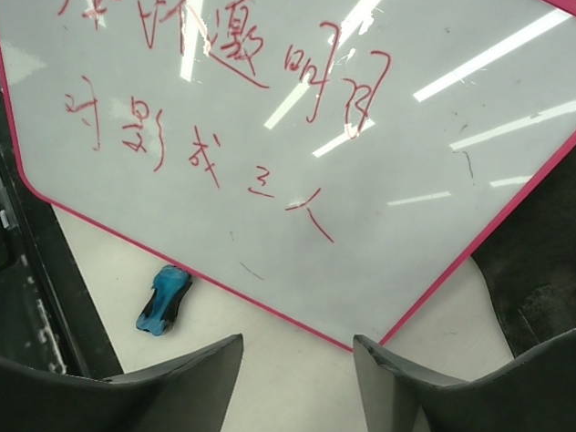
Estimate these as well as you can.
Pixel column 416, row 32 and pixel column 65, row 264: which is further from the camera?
Pixel column 65, row 264.

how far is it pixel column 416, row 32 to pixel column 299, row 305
9.3 inches.

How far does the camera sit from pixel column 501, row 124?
5.3 inches.

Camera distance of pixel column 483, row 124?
5.4 inches.

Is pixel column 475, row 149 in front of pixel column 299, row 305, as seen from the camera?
Yes.

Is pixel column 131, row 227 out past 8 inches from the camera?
Yes.

